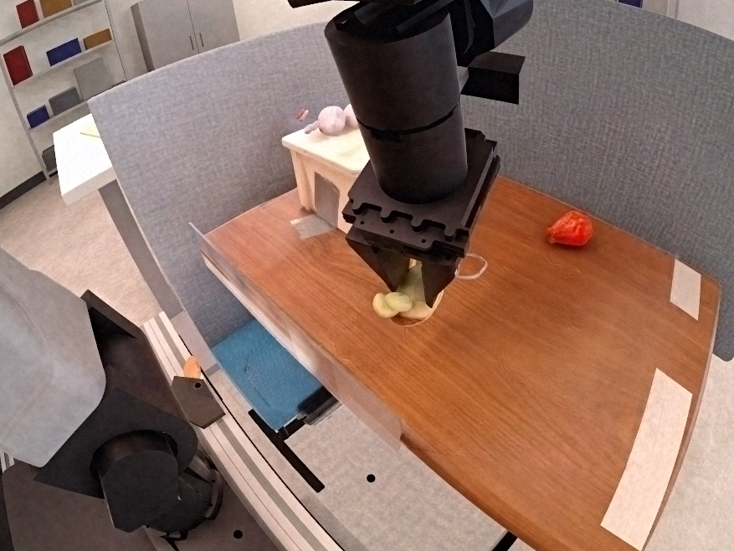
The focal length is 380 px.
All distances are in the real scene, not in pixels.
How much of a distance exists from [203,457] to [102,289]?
1595mm

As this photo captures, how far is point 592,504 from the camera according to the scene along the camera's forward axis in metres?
0.21

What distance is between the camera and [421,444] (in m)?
0.27

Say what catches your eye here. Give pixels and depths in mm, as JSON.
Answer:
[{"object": "pale pink plush toy", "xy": [335, 115], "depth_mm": 431}]

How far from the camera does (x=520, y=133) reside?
495 mm

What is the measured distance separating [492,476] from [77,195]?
0.75 m

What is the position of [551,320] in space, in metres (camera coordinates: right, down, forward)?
(0.180, 0.044, 0.345)

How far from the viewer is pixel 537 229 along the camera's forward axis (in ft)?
1.47

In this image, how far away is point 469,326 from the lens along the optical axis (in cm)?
34.8

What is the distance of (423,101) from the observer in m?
0.16

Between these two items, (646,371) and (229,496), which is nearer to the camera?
(229,496)

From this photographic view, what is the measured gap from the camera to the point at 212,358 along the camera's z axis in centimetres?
109.4

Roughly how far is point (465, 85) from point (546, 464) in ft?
0.92

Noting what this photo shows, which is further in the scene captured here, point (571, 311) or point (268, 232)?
point (268, 232)

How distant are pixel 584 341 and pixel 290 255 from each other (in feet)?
1.08

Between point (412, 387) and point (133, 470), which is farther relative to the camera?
point (412, 387)

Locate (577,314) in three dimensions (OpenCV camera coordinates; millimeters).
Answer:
(213, 40, 346)

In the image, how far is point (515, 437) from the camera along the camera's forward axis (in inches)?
10.44
